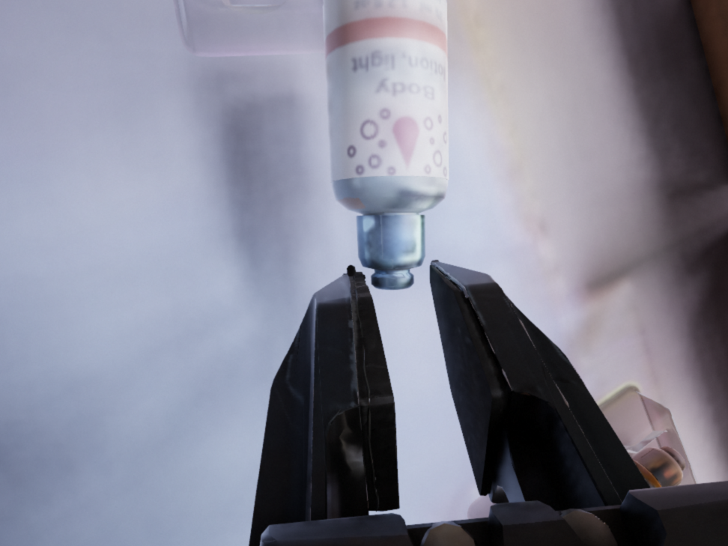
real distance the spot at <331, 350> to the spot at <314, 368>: 0.004 metres.
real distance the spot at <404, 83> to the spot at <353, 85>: 0.011 metres.
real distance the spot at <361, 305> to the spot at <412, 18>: 0.060 metres.
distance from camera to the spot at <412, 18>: 0.087 metres.
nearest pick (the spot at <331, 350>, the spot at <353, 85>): The spot at <331, 350>.
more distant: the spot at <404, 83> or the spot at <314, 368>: The spot at <404, 83>.
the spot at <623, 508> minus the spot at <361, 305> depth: -0.045 metres.
